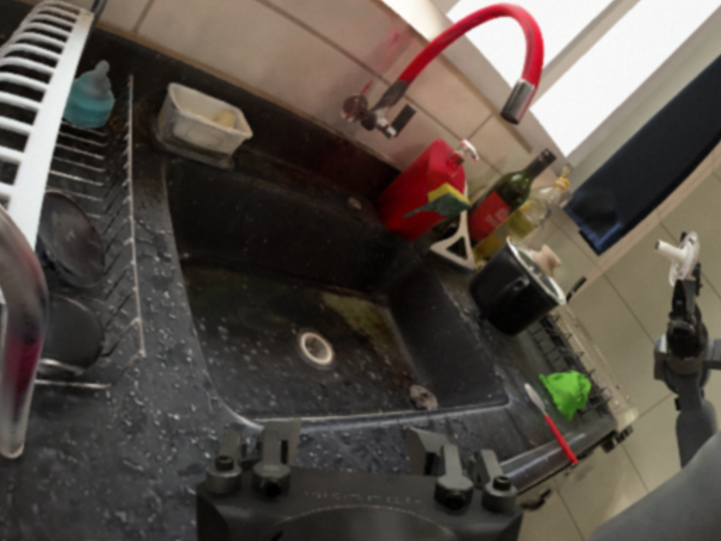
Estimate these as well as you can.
If the gripper moves 400mm in the direction it points, is it still short of the red flexible tap at column 534, row 60, or not?
Answer: nope
Tell me if the white tub at column 213, row 131 is further right than the fingers.
Answer: nope
Ignoring left-right and up-down, how far ahead of the fingers along the approach axis is the white tub at column 213, row 131? Tell me briefly.
Answer: 264mm.
If the hand keeps moving straight where it points, how far until the fingertips are level with the spot at pixel column 259, row 369? Tell me briefly.
Answer: Approx. 283mm.
Would you say the red flexible tap at column 534, row 60 is left or right of the gripper? Tell me briefly.
Answer: Looks like right.
teleop check: sideways distance from claw to the spot at pixel column 259, row 369? Tell me briefly.
Answer: It's 107mm to the left.
in gripper-cam coordinates, is the red flexible tap at column 534, row 60 an up move or a down move? Tell me briefly.
Answer: Go up.
